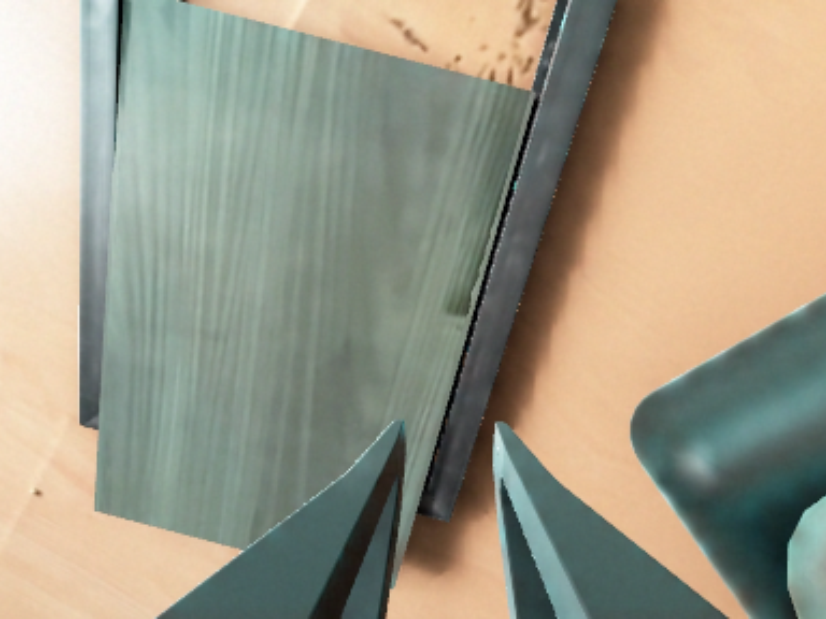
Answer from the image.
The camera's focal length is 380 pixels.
Prompt: remaining end effector advance to point (231, 22)? Use inches. Write numbers in words.
Response: Five inches

Prompt: remaining end effector advance to point (121, 456)? Use inches. Write numbers in words.
Response: Three inches

Prompt: I need to line up with point (231, 22). How far sideways? Use inches. Write numbers in words.
Response: Left by four inches

Prompt: How far is point (231, 22) displaced vertically from the end effector's aim, in the end effector frame? Use inches. Write numbers in words.
Response: Up by five inches

Prompt: Is the tool tip left of point (121, 456)?
Response: No

